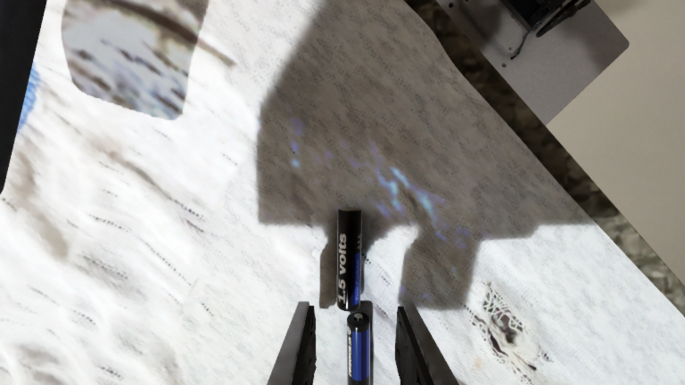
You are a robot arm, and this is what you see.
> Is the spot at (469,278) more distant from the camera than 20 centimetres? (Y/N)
N.
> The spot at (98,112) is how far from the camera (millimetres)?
95 millimetres.
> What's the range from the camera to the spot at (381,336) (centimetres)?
10.5 centimetres.
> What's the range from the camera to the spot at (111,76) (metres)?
0.091 metres.
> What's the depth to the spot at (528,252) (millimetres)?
101 millimetres.
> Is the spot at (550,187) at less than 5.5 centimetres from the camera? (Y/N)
N.
